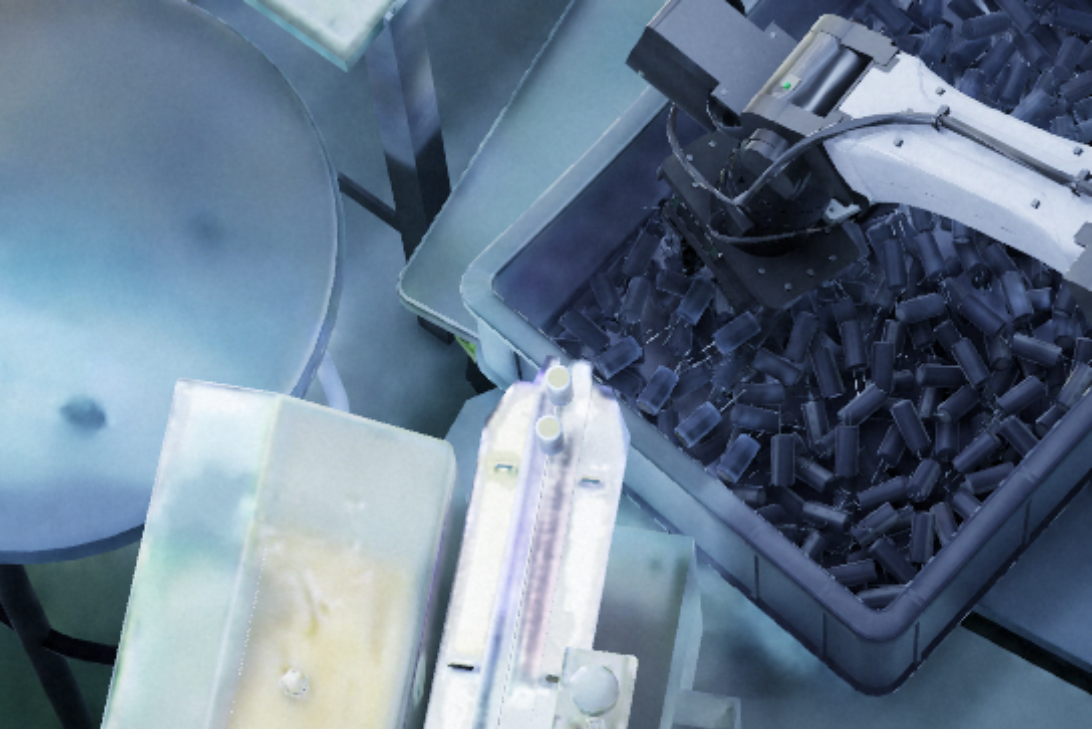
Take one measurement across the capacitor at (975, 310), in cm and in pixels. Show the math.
True span ~ 2.9 cm
Endpoints: (961, 299), (1001, 331)
Span in pixels = sqrt((1001 - 961)**2 + (331 - 299)**2) = 51 px
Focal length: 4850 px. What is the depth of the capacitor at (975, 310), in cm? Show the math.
Distance from the camera = focal length * true span / span in pixels = 4850 * 2.9 / 51 = 275.8 cm
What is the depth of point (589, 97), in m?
2.789
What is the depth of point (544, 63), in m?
2.798
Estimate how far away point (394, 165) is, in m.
2.979
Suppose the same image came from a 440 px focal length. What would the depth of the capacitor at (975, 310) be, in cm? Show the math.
Distance from the camera = focal length * true span / span in pixels = 440 * 2.9 / 51 = 25.0 cm
